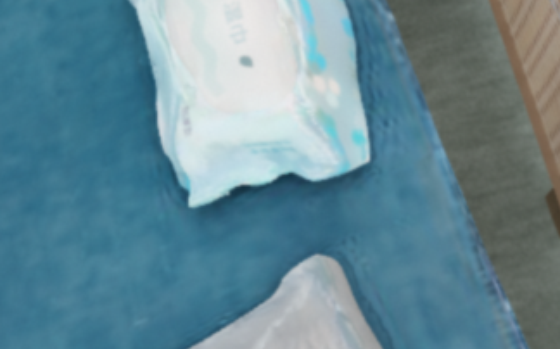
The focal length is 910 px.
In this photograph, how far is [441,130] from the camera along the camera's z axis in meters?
1.368

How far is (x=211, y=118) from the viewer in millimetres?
547

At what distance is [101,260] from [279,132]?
13.9cm

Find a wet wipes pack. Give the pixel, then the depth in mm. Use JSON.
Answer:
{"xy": [246, 82], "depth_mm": 550}

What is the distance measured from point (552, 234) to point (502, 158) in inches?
5.24

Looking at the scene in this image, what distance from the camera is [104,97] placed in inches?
24.21

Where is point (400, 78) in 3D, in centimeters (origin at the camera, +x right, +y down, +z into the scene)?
(8.2, -6.6, 62.0)

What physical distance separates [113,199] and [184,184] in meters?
0.047

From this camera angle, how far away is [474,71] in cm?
140.3

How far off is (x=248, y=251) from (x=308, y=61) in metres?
0.125

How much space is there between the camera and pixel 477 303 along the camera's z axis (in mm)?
566

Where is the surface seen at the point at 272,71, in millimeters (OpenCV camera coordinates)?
(-5, -62, 551)

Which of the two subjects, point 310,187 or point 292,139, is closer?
point 292,139

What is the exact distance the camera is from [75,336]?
55.9 centimetres

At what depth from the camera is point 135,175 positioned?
0.595 metres

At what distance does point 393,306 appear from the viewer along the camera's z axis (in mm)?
565
